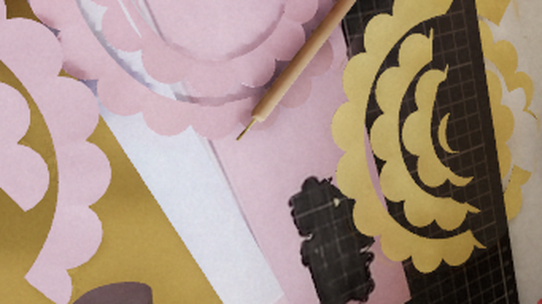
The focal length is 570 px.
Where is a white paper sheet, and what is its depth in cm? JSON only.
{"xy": [247, 285], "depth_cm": 27.3}
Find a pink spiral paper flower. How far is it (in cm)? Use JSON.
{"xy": [78, 174], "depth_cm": 22.9}
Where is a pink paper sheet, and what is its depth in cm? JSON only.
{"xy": [258, 161], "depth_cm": 27.2}
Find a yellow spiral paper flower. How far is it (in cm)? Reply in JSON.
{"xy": [356, 182], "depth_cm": 30.0}
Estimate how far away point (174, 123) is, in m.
0.25
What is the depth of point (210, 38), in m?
0.26
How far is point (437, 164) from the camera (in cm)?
33.0
